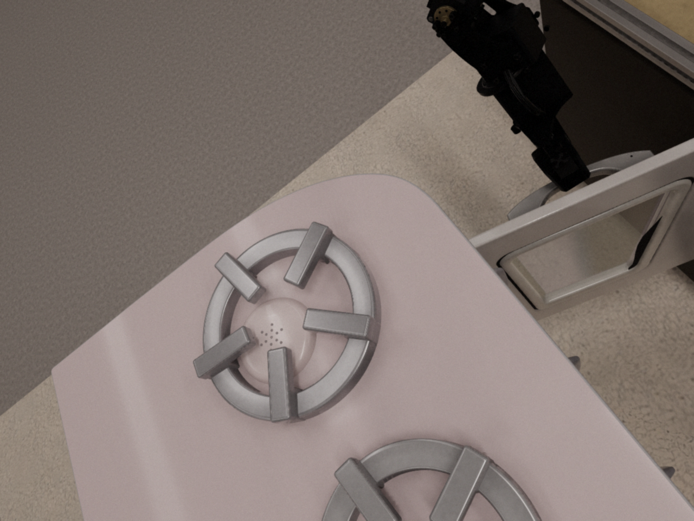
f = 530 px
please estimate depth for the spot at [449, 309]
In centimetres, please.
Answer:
roughly 33.2 centimetres
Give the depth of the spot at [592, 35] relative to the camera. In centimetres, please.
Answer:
roughly 53.0 centimetres
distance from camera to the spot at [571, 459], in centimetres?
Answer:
roughly 27.7 centimetres
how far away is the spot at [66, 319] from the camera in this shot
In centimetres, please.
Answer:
roughly 120.1 centimetres
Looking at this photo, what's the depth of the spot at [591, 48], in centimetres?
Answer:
roughly 54.6 centimetres
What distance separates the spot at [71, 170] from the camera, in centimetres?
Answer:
roughly 139.6 centimetres
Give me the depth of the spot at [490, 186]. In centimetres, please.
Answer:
roughly 89.1 centimetres
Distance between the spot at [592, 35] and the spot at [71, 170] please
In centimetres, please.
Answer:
roughly 130.8 centimetres
